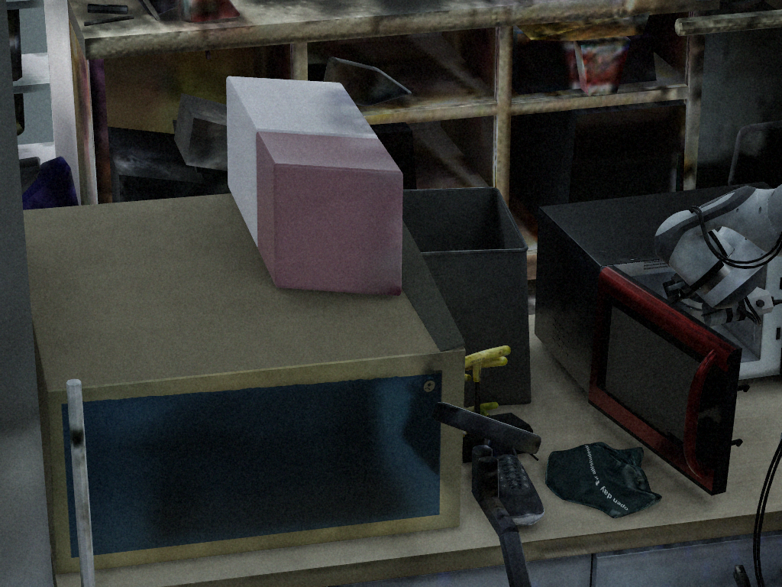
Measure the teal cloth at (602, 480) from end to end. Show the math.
Physical size ~ 15.8 cm
Edges: (552, 492), (643, 471)
Size in the image = sqrt((643 - 552)**2 + (492 - 471)**2) = 93 px
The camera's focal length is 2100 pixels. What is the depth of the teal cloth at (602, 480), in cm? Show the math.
Depth = focal length * physical size / size in the image = 2100 * 15.8 / 93 = 356.8 cm
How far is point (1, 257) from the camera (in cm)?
302.5
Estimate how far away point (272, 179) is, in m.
3.465
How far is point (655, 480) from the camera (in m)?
3.603
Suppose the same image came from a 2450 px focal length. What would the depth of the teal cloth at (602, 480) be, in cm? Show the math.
Depth = focal length * physical size / size in the image = 2450 * 15.8 / 93 = 416.2 cm
